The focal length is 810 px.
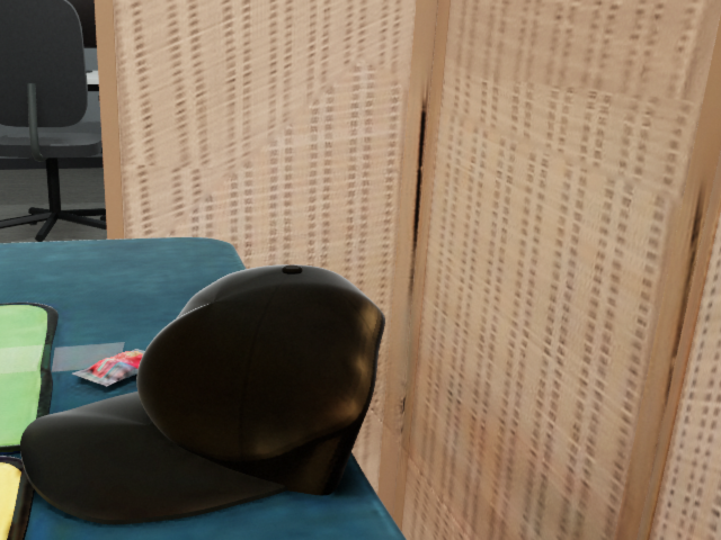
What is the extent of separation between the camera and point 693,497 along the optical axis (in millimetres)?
645

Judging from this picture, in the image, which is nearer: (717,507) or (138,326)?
(717,507)

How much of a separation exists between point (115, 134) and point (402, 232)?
459 millimetres

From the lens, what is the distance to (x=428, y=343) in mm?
1180

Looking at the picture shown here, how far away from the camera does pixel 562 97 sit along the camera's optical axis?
86.7 cm

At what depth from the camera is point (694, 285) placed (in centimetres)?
71.9

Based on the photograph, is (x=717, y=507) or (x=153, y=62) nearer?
(x=717, y=507)

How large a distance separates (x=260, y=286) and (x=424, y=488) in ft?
2.604

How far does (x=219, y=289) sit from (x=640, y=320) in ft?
1.474

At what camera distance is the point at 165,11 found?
115.5 cm

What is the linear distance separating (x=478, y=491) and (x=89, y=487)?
28.37 inches

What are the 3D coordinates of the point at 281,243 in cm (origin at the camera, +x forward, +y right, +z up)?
(122.1, -12.0, 4.0)

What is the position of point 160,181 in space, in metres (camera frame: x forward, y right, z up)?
(1.228, -0.305, 0.135)

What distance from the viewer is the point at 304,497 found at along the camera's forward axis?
479 mm

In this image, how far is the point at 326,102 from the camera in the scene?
45.28 inches

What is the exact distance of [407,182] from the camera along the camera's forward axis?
1.164 meters

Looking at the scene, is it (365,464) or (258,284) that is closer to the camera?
(258,284)

